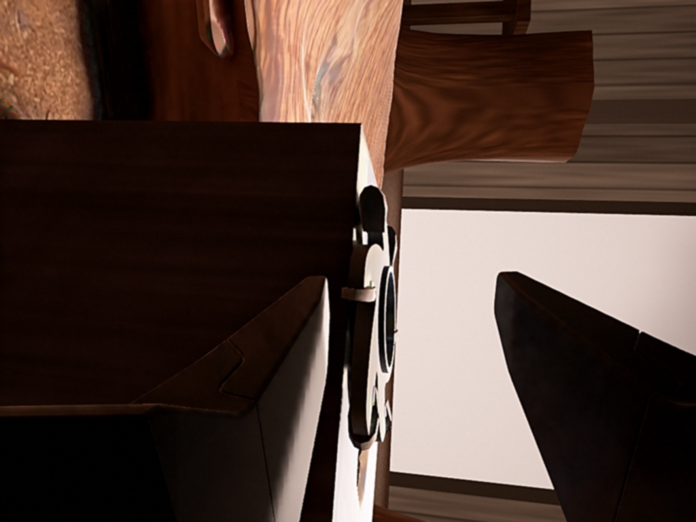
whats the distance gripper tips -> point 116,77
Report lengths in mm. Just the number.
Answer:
359
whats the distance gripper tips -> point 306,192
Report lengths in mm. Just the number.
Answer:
60
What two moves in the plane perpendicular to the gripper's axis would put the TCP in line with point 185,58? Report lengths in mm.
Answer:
left: 132 and up: 27
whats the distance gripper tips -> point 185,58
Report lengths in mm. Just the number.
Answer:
308
